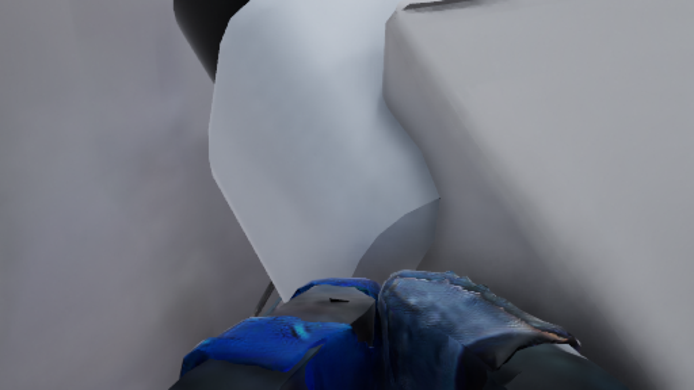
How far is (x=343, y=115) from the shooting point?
80 millimetres

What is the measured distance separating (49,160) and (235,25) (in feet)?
3.284

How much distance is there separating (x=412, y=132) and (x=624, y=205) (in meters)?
0.025

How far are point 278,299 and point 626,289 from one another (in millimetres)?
1787

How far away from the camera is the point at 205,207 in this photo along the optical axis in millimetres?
1405

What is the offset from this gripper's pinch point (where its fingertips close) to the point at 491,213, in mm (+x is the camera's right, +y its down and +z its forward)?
(12, -11, -12)

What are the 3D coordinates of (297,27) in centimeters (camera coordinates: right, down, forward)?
(-0.7, -2.3, 8.8)

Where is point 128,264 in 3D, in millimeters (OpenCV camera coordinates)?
(-406, 130, 1203)

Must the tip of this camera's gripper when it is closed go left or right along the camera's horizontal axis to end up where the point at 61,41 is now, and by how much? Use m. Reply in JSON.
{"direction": "left", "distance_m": 0.432}

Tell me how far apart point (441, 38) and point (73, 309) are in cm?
114.1

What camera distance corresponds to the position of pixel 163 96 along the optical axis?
1.211 meters

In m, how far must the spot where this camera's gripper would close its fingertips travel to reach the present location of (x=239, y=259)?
1.527

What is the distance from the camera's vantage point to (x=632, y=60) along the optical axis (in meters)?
0.087

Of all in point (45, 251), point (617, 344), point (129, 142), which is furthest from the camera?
point (129, 142)

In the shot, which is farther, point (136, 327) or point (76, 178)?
point (136, 327)

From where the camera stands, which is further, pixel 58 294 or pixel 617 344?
pixel 58 294

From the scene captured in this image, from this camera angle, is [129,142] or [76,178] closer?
[76,178]

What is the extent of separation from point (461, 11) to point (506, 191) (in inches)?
1.07

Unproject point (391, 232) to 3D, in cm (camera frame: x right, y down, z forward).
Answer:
(0.5, 0.4, 7.7)

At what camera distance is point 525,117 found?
73 millimetres

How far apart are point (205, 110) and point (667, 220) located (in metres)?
1.325

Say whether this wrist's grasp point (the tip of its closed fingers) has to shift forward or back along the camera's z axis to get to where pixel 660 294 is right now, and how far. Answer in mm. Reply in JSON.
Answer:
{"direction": "back", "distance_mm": 19}

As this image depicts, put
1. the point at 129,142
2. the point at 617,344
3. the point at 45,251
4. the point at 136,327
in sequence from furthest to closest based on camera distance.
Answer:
1. the point at 136,327
2. the point at 129,142
3. the point at 45,251
4. the point at 617,344

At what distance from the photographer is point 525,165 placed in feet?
0.227

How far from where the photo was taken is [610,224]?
67 millimetres

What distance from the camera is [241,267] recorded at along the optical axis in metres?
1.599

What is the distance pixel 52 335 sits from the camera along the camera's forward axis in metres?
1.059
